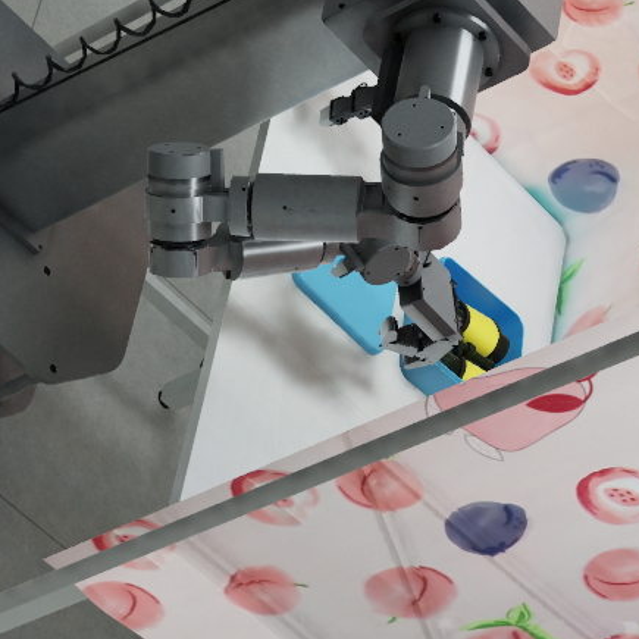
Which is nearer to the camera, would you say: the spot at pixel (298,184) or the spot at pixel (244,169)? -> the spot at pixel (298,184)
Estimate the camera's range to the spot at pixel (193,212). Roughly is fine. Don't use digits. -> three hundred sixty-six centimetres
Distance of the spot at pixel (457,9) from the lens? Roughly is fine. Don't use digits. -> three hundred sixty-nine centimetres
